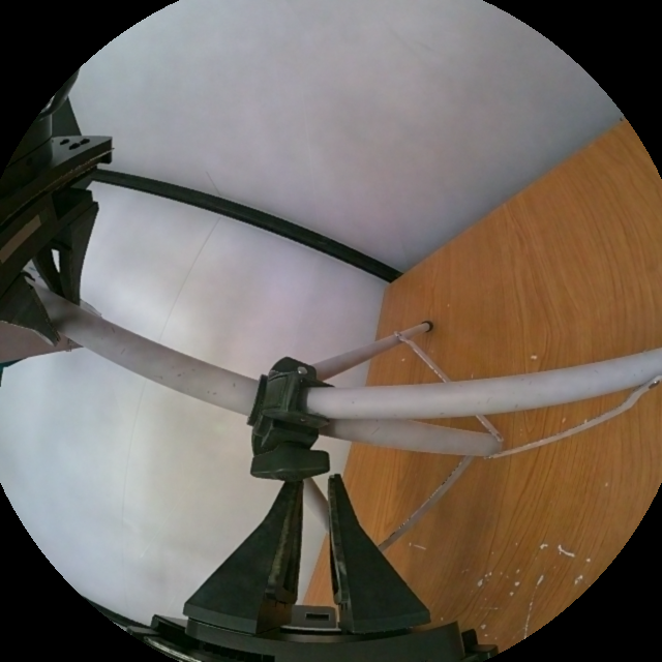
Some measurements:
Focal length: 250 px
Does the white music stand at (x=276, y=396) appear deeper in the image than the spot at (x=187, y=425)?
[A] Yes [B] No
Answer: B
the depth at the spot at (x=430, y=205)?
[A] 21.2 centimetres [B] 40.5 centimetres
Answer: B
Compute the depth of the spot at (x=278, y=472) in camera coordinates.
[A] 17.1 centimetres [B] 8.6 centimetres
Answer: B
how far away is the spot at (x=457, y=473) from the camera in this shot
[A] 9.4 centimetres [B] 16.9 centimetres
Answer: B
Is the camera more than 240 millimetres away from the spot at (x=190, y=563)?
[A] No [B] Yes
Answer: B
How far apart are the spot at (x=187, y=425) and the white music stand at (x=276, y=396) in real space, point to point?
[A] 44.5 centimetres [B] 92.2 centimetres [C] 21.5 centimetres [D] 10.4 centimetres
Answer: A
